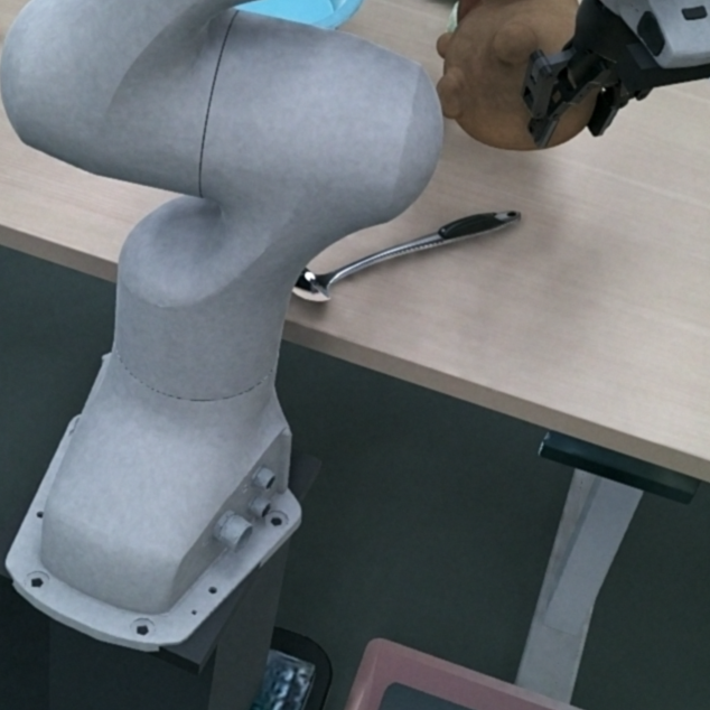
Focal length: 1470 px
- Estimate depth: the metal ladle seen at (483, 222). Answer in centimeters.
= 133.1
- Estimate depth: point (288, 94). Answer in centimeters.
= 79.6
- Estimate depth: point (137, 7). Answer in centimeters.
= 75.5
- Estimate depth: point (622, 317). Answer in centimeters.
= 129.0
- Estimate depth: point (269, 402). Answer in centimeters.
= 100.2
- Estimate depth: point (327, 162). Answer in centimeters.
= 80.4
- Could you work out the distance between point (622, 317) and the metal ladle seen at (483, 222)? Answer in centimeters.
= 15.3
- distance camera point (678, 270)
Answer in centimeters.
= 134.8
